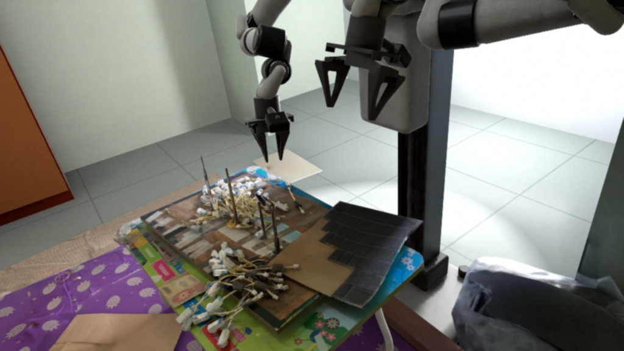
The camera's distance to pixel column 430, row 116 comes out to 104.4 cm.
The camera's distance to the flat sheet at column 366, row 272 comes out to 65.2 cm.
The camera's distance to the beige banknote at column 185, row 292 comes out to 69.8 cm.
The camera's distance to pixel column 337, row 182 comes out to 237.8 cm.
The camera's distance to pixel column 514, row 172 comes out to 226.8 cm.
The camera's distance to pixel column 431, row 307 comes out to 126.6 cm.
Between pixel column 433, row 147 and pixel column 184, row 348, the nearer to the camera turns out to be pixel column 184, row 348.
